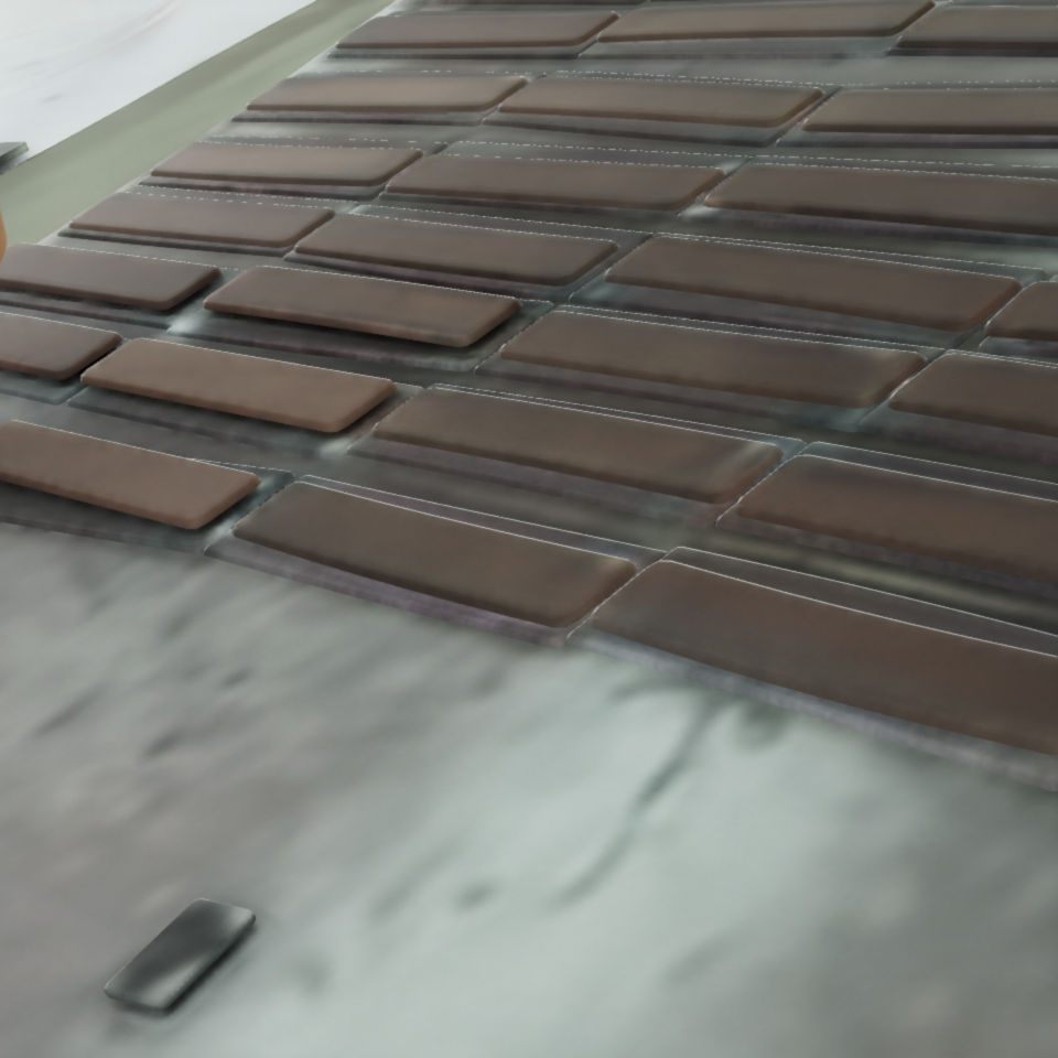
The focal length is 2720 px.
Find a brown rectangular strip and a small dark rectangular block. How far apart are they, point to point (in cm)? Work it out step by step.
Brown rectangular strip: pixel (460, 317), depth ≈ 37.2 cm
Small dark rectangular block: pixel (202, 921), depth ≈ 26.7 cm
Gap across the image ≈ 7.4 cm
Depth gap = 37.2 − 26.7 = 10.5 cm
Straight-line distance = √(gap across the image² + depth gap²) = √(7.4² + 10.5²) = 12.8 cm
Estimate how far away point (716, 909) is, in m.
0.243
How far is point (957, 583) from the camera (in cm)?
27.4
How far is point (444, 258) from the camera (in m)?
0.396
